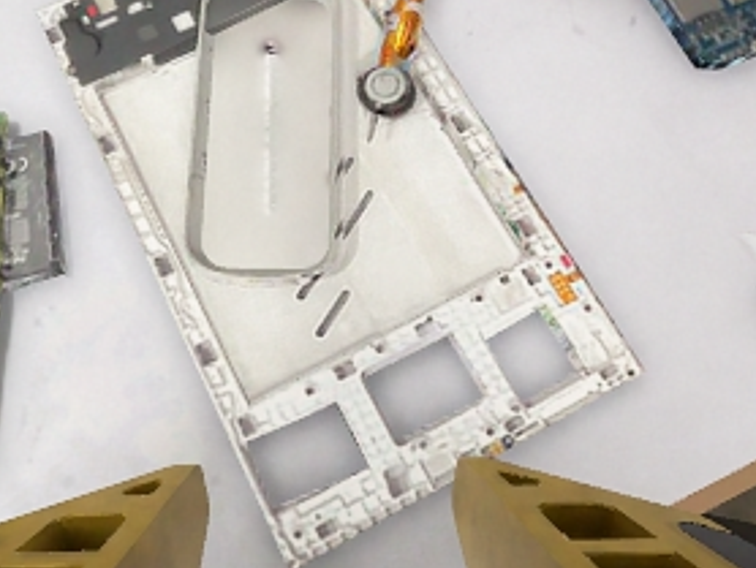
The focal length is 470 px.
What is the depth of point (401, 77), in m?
0.166
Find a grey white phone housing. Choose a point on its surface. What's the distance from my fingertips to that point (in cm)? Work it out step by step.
Where the fingertips would meet: pixel (330, 484), depth ≈ 9.5 cm
Grey white phone housing: pixel (333, 1), depth ≈ 17.3 cm
Forward = object depth - fingertip depth = 17.3 - 9.5 = 7.8 cm
Right of the fingertips ≈ 0.4 cm
Down from the fingertips ≈ -15.4 cm
Distance = √(forward² + right² + down²) = √(7.8² + 0.4² + (-15.4)²) = 17.3 cm
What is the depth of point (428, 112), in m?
0.167
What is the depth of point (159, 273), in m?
0.152
